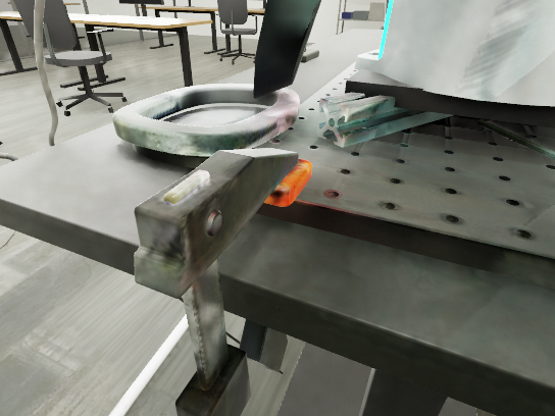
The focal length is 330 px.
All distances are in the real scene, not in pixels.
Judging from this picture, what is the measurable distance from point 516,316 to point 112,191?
0.191 m

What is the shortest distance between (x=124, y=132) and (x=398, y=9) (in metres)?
0.193

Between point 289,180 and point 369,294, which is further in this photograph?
point 289,180

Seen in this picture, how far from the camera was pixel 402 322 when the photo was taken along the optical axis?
0.114 m

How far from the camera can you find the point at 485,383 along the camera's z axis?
0.106 m

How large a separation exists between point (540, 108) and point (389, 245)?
0.124m

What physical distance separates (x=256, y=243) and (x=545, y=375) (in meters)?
0.103

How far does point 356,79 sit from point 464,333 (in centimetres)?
16.9

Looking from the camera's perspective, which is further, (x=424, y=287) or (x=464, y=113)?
(x=464, y=113)

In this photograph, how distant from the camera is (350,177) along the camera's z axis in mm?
172

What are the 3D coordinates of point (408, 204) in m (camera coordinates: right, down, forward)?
(0.059, -0.002, 0.152)

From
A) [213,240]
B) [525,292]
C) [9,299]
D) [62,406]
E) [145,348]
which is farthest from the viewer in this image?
[9,299]

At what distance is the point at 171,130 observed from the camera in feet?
0.630

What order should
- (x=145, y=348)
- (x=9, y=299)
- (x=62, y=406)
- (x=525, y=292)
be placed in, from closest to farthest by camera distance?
(x=525, y=292), (x=62, y=406), (x=145, y=348), (x=9, y=299)

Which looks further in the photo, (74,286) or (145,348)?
(74,286)

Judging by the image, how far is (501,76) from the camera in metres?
0.177

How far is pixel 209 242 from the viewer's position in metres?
0.102

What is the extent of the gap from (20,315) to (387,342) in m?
1.444

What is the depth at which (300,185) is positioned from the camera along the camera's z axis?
0.511 ft

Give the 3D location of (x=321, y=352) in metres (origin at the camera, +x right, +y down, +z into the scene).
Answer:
(0.112, 0.368, 0.869)

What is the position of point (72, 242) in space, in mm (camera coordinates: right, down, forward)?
(-104, 17, 166)

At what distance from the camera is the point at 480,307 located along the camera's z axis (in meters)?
0.120

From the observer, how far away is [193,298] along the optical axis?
11.2 cm
